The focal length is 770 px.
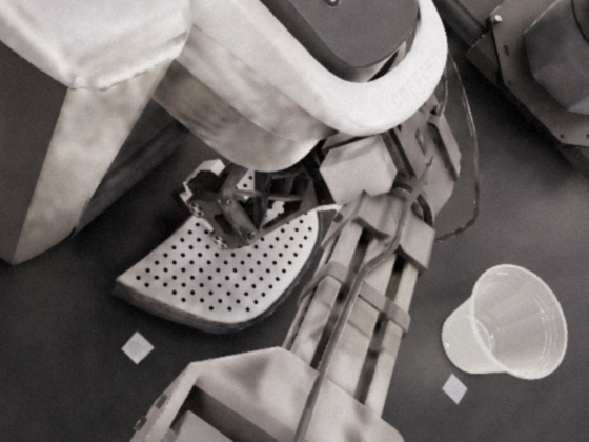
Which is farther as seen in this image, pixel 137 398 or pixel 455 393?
pixel 455 393

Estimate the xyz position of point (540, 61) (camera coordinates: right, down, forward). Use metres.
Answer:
(0.252, -0.164, 0.786)

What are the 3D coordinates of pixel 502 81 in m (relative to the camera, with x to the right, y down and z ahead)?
(0.211, -0.142, 0.778)

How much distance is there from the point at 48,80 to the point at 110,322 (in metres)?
0.283

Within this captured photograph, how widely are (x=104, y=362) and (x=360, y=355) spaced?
310 mm

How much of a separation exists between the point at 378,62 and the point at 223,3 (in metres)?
0.074

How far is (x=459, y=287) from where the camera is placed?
2.308 ft

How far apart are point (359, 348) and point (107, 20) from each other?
16.3 centimetres

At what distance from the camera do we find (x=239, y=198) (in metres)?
0.544

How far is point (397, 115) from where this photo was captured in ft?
1.150

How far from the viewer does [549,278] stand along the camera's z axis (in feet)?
2.471

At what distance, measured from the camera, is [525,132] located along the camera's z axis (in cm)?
82.0

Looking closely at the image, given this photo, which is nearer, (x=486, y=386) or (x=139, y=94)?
(x=139, y=94)

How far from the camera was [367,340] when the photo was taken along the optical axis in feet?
0.974

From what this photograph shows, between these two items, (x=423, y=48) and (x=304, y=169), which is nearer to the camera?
(x=423, y=48)

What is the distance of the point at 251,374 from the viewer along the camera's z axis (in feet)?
0.802

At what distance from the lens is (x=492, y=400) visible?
671 mm

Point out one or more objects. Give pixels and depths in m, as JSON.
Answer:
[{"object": "clear plastic cup", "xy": [519, 308], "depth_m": 0.668}, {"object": "perforated drip tray", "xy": [194, 302], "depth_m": 0.559}]
